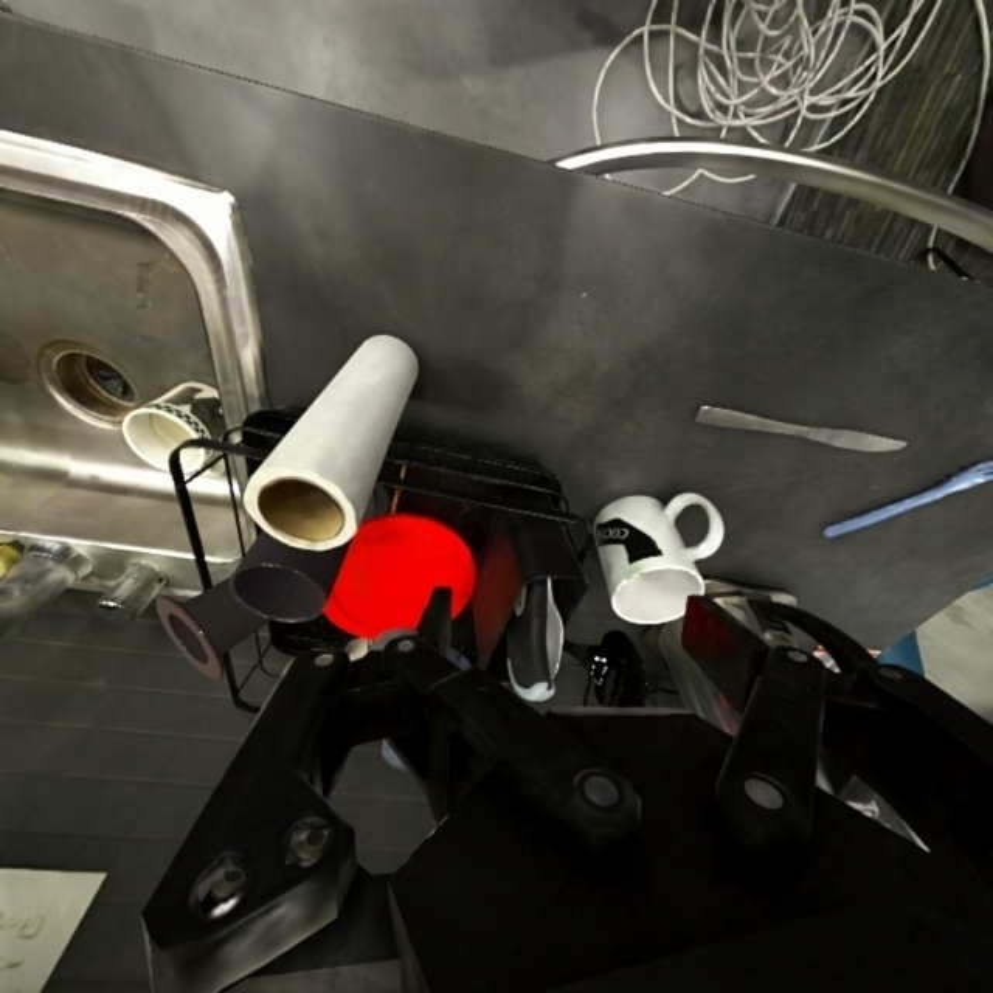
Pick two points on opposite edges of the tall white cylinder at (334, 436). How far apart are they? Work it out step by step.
True span ≈ 5.1 cm
Opposite edges: (305, 412), (378, 473)
Span in pixels = √((378 - 305)² + (473 - 412)²) = 95 px
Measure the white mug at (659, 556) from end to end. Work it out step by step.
True span ≈ 12.7 cm
Opposite edges: (656, 499), (663, 621)
Span in pixels = √((663 - 656)² + (621 - 499)²) = 122 px
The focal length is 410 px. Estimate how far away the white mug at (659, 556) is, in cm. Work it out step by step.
Distance from the camera = focal length × true span / span in pixels = 410 × 12.7 / 122 = 42.7 cm
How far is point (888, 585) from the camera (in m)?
0.54
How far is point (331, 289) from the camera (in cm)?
32.4
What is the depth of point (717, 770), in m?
0.07
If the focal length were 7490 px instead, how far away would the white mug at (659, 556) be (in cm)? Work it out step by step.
Distance from the camera = focal length × true span / span in pixels = 7490 × 12.7 / 122 = 779.7 cm
